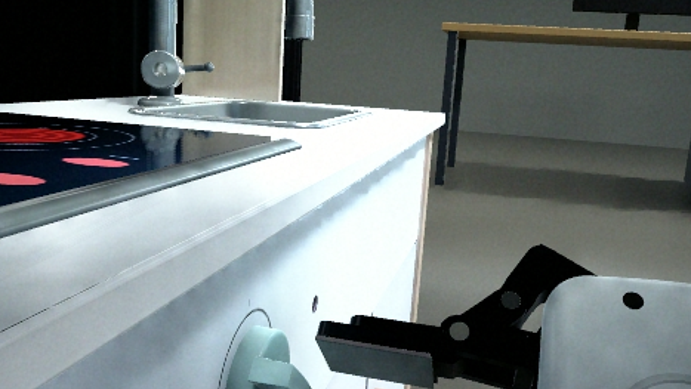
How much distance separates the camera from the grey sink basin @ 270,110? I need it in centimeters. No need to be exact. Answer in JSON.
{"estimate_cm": 61}
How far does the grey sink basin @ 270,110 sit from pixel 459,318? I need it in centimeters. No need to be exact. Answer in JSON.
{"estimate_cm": 42}
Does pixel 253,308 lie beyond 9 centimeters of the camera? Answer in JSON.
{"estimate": true}
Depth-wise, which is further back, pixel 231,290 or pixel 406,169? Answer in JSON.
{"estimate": "pixel 406,169"}
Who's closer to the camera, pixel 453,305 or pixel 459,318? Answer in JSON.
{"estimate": "pixel 459,318"}
